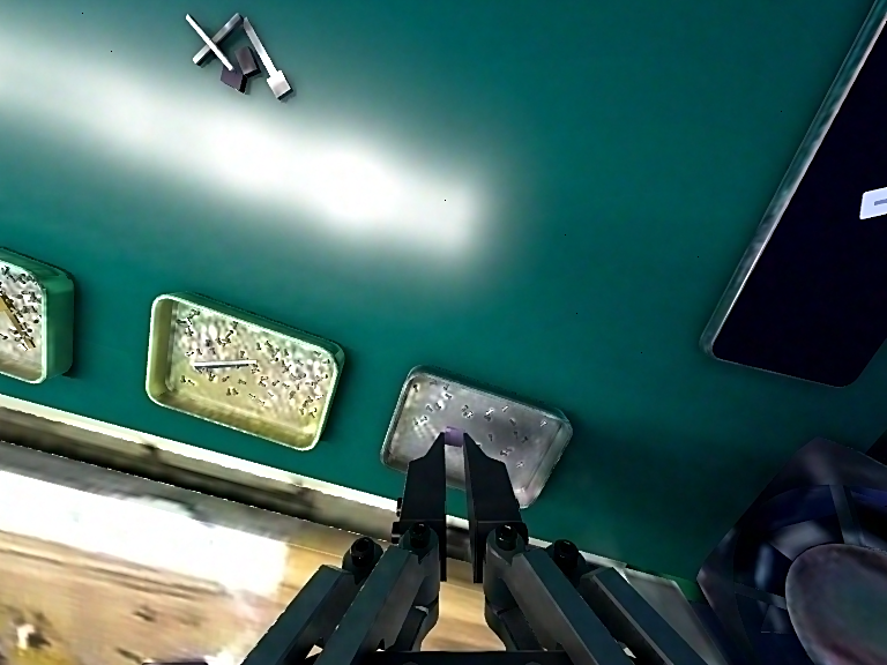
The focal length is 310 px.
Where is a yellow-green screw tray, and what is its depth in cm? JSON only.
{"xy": [278, 385], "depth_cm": 16.7}
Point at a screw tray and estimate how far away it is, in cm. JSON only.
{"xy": [27, 281], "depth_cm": 15.3}
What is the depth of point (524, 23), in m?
0.12
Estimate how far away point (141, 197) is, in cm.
14.4
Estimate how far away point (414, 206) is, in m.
0.14
